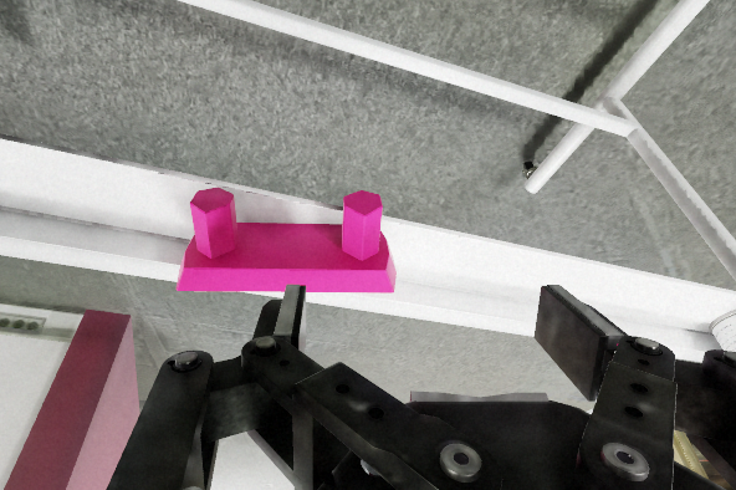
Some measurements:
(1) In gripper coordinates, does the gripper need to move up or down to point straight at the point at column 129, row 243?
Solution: down
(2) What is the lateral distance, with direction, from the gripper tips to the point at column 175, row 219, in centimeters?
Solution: 14.9 centimeters to the left
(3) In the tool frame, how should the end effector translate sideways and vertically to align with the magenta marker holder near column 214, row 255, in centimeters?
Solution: 11.0 centimeters to the left and 2.0 centimeters down
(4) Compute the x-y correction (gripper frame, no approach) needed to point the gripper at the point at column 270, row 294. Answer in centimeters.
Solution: 8.5 centimeters to the left and 7.6 centimeters down
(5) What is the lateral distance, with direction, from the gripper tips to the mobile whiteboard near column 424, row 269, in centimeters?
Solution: 4.5 centimeters to the right
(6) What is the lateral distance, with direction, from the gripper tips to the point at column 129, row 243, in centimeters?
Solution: 18.3 centimeters to the left
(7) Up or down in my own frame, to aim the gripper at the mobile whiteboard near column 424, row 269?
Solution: down
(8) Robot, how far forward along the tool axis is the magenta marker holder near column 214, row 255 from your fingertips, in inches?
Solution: 4.0 inches
